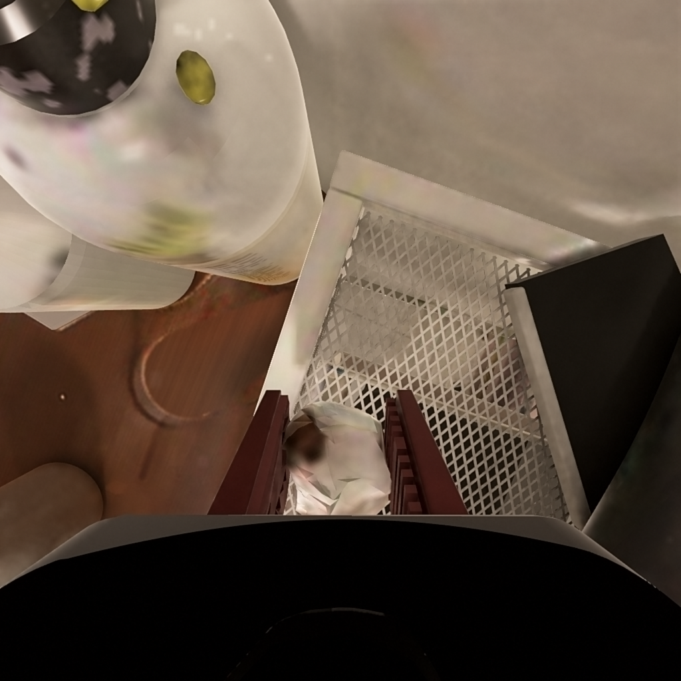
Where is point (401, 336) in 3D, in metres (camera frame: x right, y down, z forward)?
(0.022, -0.002, 0.137)

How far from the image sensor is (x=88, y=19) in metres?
0.059

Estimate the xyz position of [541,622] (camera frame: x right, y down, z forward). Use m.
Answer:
(0.009, 0.013, 0.018)

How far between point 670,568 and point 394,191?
0.438 feet

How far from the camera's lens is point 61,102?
0.227ft

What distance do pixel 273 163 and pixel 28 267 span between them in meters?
0.121

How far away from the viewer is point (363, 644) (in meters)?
0.018

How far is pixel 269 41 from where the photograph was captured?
87 millimetres

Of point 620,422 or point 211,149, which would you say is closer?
point 211,149

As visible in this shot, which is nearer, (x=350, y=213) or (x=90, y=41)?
(x=90, y=41)

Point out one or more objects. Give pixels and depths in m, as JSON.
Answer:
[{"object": "white mesh container", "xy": [296, 357], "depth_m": 0.135}]

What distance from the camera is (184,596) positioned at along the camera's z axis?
18mm

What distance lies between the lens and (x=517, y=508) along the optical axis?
0.473ft

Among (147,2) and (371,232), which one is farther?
(371,232)

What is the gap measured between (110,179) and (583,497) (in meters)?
0.165

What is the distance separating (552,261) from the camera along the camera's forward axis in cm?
13.1

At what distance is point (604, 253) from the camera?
0.401 feet
